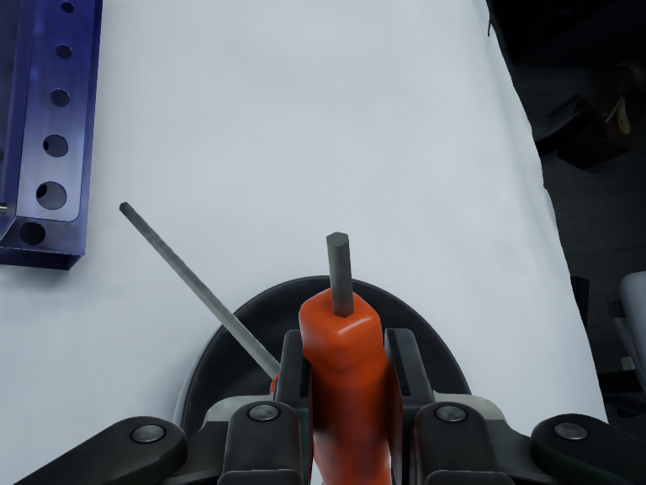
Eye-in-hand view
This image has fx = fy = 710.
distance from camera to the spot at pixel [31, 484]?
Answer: 10.1 centimeters
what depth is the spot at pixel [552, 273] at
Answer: 50.5 centimeters
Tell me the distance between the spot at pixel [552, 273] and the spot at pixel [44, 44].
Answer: 36.1 centimeters
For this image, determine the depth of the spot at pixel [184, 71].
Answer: 42.6 centimeters
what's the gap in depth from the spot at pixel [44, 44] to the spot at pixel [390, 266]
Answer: 16.1 centimeters
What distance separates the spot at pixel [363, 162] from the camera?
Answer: 46.9 centimeters
